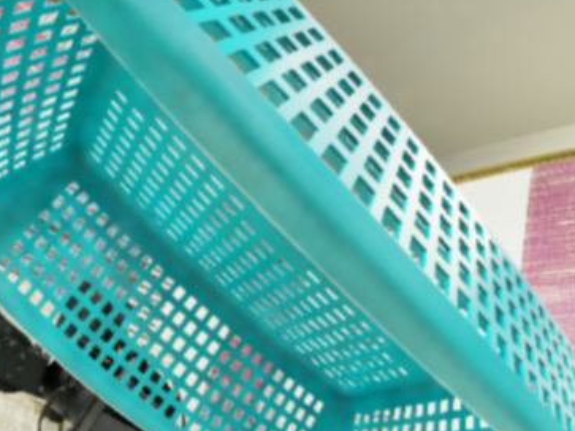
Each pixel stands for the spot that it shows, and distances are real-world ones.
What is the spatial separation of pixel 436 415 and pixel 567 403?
4.84 inches

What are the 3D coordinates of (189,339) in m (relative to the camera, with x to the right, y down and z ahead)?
(-0.070, 0.081, 0.288)

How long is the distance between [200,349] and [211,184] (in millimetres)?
119

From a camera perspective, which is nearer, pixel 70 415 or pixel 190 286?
pixel 190 286

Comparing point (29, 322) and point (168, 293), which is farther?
point (168, 293)

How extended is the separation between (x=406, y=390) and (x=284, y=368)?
92 mm

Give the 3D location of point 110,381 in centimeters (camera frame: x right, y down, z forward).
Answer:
(-12.1, 9.9, 25.7)

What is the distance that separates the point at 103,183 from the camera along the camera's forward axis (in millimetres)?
289

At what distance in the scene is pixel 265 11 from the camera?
0.122 metres

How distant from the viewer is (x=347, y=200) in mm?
70

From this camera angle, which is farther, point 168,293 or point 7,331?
point 7,331

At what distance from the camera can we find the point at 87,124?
0.260 m

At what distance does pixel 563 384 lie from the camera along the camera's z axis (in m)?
0.136

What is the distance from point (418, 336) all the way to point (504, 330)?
67 millimetres

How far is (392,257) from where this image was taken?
0.233 ft

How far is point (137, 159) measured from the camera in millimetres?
257

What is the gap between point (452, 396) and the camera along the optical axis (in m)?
0.238
